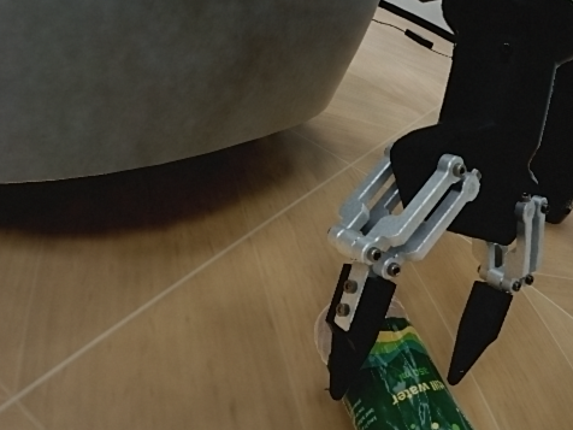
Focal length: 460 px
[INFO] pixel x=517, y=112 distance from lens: 173 mm
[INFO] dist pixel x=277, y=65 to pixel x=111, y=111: 113 mm
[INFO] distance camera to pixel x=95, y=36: 168 mm
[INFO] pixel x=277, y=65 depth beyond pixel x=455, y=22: 81 mm
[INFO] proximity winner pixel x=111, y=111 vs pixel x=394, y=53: pixel x=111, y=111
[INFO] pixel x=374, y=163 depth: 526 mm
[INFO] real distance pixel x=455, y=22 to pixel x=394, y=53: 1188 mm
